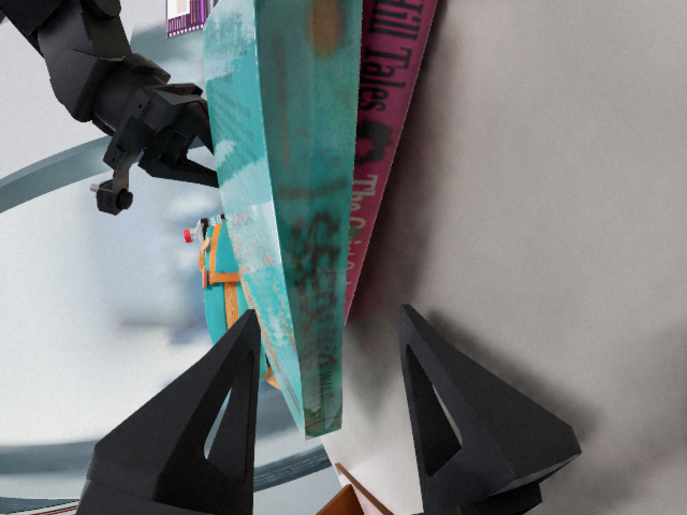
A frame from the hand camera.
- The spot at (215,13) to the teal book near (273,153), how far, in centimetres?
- 9.1 cm
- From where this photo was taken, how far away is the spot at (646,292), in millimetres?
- 40 mm
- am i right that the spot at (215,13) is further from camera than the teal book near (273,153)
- yes
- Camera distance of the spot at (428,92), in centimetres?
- 8.7 cm
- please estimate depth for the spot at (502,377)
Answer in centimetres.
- 8.6 cm
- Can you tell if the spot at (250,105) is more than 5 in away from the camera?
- no
